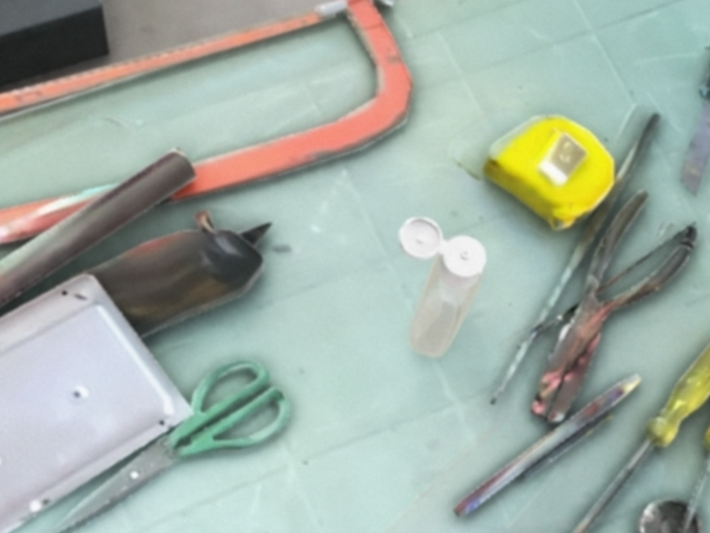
* **the orange hacksaw @ (265,159) depth (m):** 0.761
* **range the pliers @ (575,366) to the orange hacksaw @ (265,159) (m):** 0.230
* **estimated 3D distance, the spot at (606,91) to the grey metal cover plate @ (63,400) (m):** 0.403
